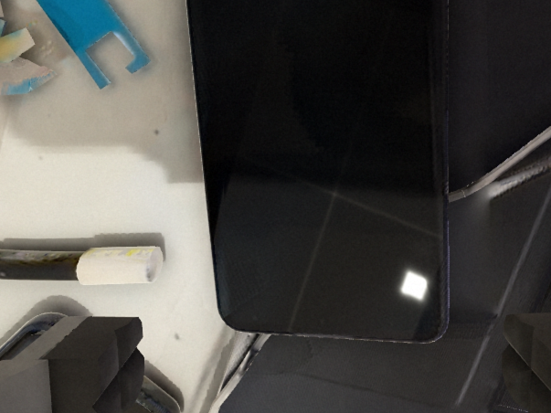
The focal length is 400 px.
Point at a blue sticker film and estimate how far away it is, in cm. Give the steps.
Position in the image: (79, 5)
Edges: (69, 46), (116, 13)
Size in pixels = √((116 − 69)² + (46 − 13)²) = 57 px
True size ≈ 2.0 cm
Depth = focal length × true size / size in pixels = 400 × 2.0 / 57 = 14.0 cm
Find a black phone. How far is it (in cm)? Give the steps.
Position in the image: (365, 89)
Edges: (192, 74), (448, 74)
Size in pixels = 448 − 192 = 256 px
True size ≈ 7.8 cm
Depth = focal length × true size / size in pixels = 400 × 7.8 / 256 = 12.2 cm
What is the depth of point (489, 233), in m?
0.144
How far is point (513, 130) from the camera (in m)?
0.137
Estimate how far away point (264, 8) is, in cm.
12.0
